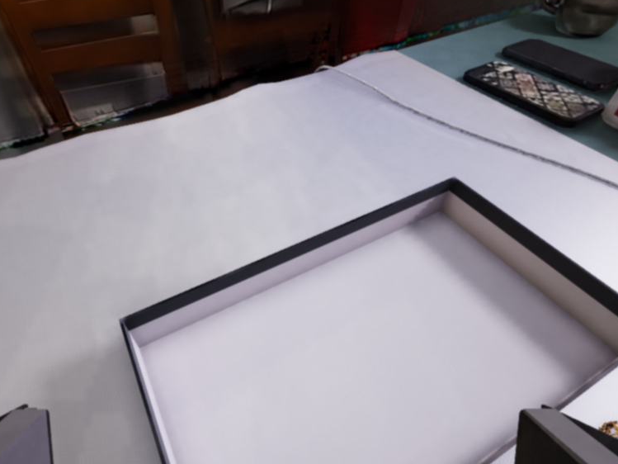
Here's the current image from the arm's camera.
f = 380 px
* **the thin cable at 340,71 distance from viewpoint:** 57.8 cm
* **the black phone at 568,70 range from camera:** 59.9 cm
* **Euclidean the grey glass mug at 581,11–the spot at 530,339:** 65.4 cm
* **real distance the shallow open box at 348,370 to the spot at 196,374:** 10.8 cm
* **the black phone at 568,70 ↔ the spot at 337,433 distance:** 62.0 cm
